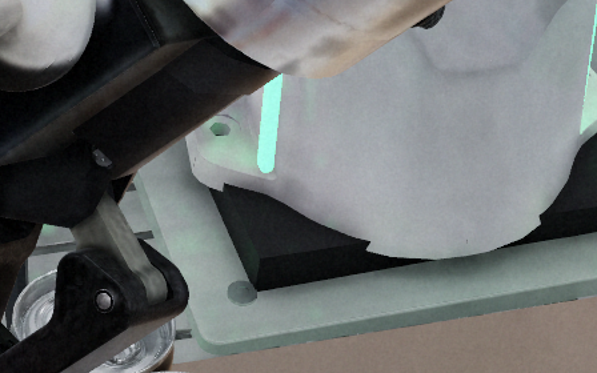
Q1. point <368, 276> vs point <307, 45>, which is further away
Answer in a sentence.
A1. In this photo, of point <368, 276> and point <307, 45>, the more distant one is point <368, 276>.

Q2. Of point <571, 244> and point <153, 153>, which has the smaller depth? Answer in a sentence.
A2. When point <571, 244> and point <153, 153> are compared by distance to the camera, the closer is point <153, 153>.

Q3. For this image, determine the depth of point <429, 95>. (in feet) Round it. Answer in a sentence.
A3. The scene depth at point <429, 95> is 6 ft.

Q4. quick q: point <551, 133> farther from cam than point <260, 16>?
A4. Yes

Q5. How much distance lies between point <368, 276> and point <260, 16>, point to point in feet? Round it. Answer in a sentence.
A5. The real-world distance between point <368, 276> and point <260, 16> is approximately 3 ft.

